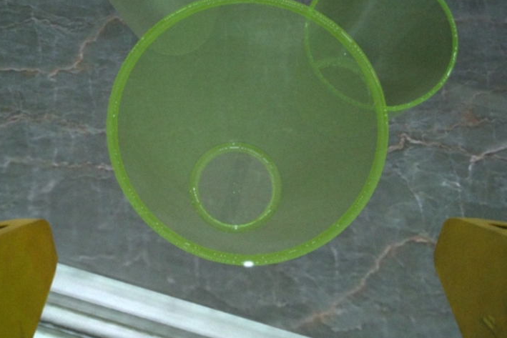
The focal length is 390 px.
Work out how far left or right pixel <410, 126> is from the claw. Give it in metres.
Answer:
Right by 0.12 m.
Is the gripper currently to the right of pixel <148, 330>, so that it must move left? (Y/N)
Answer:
Y.
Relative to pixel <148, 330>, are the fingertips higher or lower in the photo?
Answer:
Higher.
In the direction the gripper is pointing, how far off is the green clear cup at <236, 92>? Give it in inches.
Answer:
About 4 in.
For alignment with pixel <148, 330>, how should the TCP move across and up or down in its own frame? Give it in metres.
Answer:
Left by 0.06 m, down by 0.16 m.
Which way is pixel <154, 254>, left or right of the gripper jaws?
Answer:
Left.
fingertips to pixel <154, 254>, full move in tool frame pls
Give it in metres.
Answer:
Left by 0.05 m, down by 0.10 m, forward by 0.12 m.
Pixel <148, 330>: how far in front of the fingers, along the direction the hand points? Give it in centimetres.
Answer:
About 11 cm.
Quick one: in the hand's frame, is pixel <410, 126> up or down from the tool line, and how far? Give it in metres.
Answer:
Down by 0.03 m.
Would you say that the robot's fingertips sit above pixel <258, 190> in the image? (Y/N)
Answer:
N.
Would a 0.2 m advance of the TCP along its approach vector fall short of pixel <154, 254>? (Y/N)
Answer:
N.
